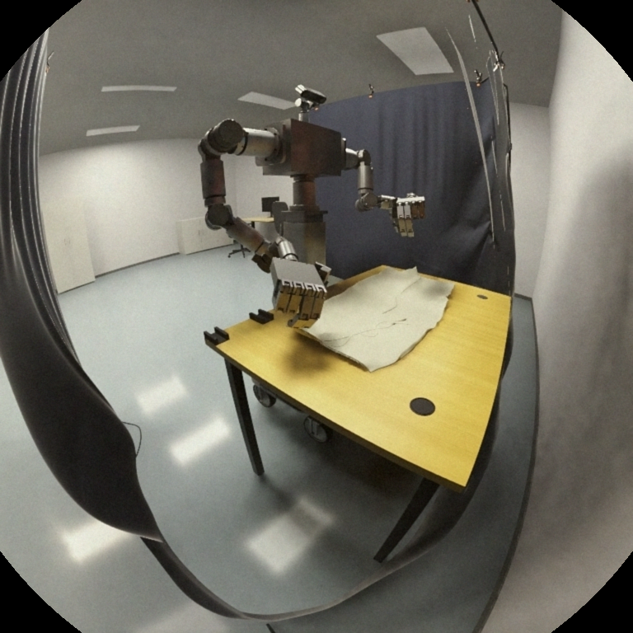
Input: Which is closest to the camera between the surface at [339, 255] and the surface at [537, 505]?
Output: surface at [537, 505]
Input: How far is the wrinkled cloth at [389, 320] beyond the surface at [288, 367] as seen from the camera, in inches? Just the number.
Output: 9
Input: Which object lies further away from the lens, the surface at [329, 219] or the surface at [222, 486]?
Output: surface at [329, 219]
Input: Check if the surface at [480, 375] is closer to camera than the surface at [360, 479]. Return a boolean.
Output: True
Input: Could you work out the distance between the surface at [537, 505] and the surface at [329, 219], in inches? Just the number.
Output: 96
